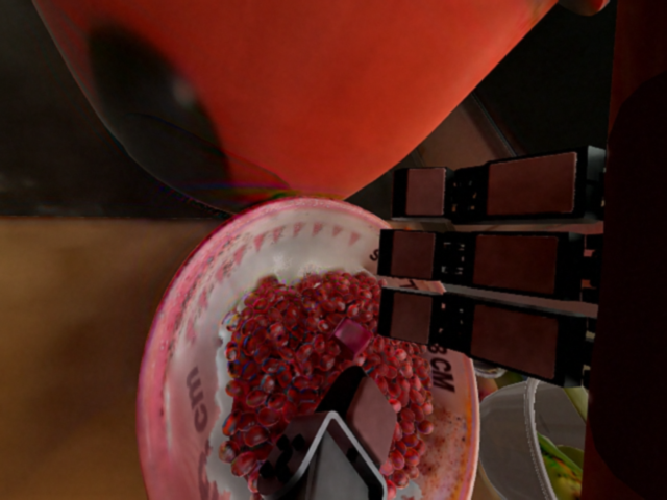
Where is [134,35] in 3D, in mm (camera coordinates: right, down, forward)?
(-70, -75, 87)

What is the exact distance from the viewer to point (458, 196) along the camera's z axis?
12.9 centimetres

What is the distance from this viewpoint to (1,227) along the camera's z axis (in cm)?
12.1

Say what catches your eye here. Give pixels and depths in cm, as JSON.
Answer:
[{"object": "magenta fruit chunk", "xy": [349, 342], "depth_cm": 14.0}]

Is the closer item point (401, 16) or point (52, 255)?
point (401, 16)

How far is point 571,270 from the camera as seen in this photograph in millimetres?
101

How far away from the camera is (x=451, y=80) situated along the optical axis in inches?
4.40

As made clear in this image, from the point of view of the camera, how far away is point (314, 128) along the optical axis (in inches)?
4.35

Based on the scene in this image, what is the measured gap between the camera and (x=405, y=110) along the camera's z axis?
0.381ft

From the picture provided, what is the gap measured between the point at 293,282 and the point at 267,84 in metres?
0.120

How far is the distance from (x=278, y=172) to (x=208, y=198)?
0.060 m

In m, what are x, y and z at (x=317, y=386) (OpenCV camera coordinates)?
(-0.008, 0.071, 0.128)

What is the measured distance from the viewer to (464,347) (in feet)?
0.403

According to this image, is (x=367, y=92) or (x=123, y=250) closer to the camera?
(x=367, y=92)

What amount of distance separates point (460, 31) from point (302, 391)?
166mm

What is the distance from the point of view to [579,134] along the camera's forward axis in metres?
0.215

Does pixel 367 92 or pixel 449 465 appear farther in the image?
pixel 449 465

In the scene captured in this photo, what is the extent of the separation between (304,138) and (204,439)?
13.8 centimetres
